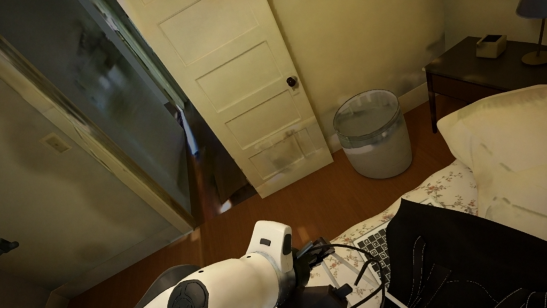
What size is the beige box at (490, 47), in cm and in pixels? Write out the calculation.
Physical size ≈ 13.6 cm
Opposite edges: (490, 58), (492, 34)
Apparent size = √((492 - 490)² + (58 - 34)²) = 24 px
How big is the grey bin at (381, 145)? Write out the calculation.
Physical size ≈ 65.4 cm
Opposite edges: (359, 93), (386, 178)
Apparent size = √((386 - 359)² + (178 - 93)²) = 89 px
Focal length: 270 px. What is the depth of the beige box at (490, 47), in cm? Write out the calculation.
Distance = focal length × physical size / apparent size = 270 × 13.6 / 24 = 153.0 cm
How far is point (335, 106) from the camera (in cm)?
219.7
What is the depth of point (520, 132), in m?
0.787
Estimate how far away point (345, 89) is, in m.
2.139
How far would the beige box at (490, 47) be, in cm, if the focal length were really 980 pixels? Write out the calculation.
Distance = focal length × physical size / apparent size = 980 × 13.6 / 24 = 555.3 cm
